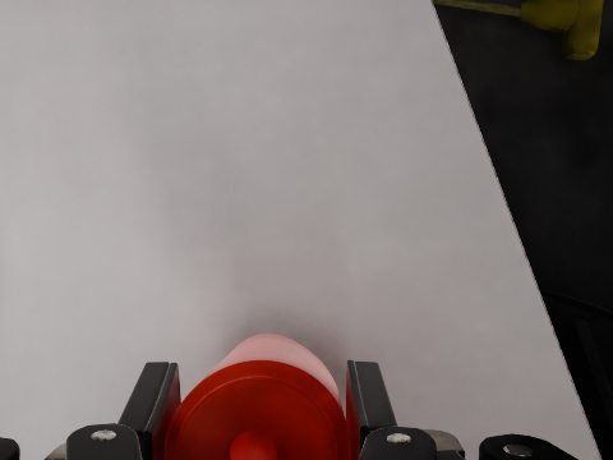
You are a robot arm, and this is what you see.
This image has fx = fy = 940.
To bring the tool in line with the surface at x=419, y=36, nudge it right.
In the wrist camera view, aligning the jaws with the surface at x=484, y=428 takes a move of 6.1 cm to the right and 2.8 cm down.
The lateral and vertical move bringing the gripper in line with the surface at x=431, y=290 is 4.6 cm to the right and 1.0 cm up.
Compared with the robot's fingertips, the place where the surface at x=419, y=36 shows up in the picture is higher.
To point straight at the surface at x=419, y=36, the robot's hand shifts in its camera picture up.
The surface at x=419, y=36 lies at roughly 26.5 cm from the camera.
